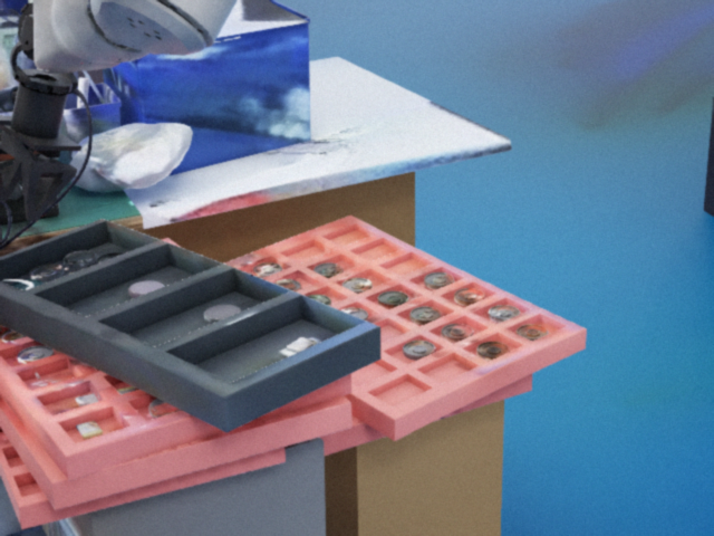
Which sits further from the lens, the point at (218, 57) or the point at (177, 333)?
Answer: The point at (218, 57)
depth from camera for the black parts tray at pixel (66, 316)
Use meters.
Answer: 1.83 meters
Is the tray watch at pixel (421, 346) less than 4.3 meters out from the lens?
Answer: Yes
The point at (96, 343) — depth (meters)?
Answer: 1.77 meters
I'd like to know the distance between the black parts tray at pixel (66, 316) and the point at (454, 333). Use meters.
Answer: 0.56 meters
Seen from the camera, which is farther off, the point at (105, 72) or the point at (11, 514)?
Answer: The point at (105, 72)
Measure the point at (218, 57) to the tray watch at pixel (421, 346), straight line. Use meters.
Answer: 0.58 meters
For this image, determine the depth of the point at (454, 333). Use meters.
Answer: 2.12 meters
